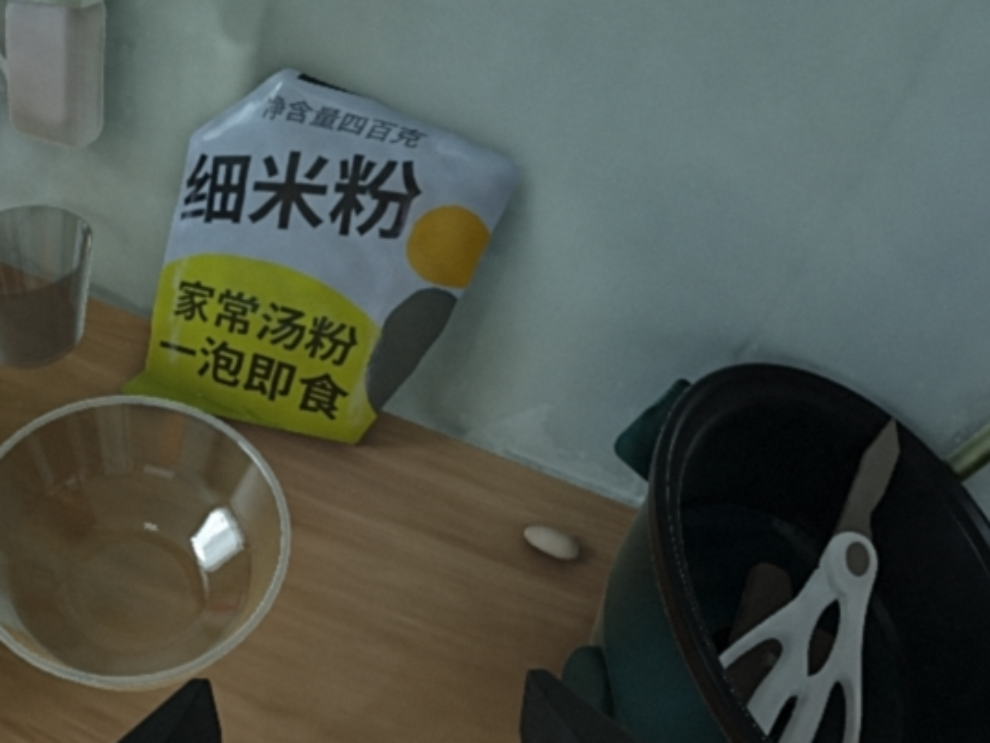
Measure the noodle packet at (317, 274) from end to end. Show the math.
True size ≈ 13.5 cm
Edge pixels: (173, 217), (445, 326)
Size in the image = √((445 − 173)² + (326 − 217)²) = 293 px
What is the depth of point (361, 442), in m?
0.359
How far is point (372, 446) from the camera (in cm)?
36.0
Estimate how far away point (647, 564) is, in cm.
21.2
